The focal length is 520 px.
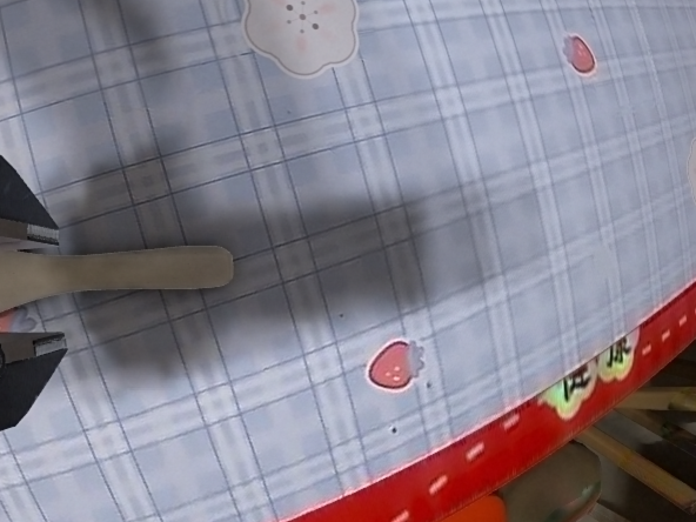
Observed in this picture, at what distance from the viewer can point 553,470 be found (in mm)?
919

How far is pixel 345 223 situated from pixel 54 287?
5.11 inches

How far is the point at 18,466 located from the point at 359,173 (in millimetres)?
206

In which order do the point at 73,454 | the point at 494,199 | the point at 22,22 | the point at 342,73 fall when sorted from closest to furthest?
the point at 22,22, the point at 73,454, the point at 342,73, the point at 494,199

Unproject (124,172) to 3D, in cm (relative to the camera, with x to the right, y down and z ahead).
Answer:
(-9.1, -3.7, 19.7)

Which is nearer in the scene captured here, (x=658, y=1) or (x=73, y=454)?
(x=73, y=454)

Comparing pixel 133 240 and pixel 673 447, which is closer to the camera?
pixel 133 240

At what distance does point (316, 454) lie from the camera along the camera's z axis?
241 mm

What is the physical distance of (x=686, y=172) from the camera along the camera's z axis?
1.181 feet

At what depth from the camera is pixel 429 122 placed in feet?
0.837

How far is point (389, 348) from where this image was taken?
0.253m

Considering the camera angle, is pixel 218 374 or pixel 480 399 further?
pixel 480 399

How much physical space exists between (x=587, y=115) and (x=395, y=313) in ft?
0.602

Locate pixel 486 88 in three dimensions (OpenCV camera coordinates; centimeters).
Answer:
(7.8, -9.2, 26.9)

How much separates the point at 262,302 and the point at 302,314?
20mm

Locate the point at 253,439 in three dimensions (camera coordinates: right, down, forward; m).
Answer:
(-0.042, 0.082, 0.227)

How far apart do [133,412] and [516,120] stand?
0.813ft

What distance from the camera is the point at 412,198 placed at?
0.830ft

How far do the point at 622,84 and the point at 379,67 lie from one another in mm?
199

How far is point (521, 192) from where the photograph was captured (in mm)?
282

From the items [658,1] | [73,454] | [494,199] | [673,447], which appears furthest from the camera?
[673,447]

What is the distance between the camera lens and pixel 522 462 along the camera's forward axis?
0.301 meters

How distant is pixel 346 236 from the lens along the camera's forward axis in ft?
0.786
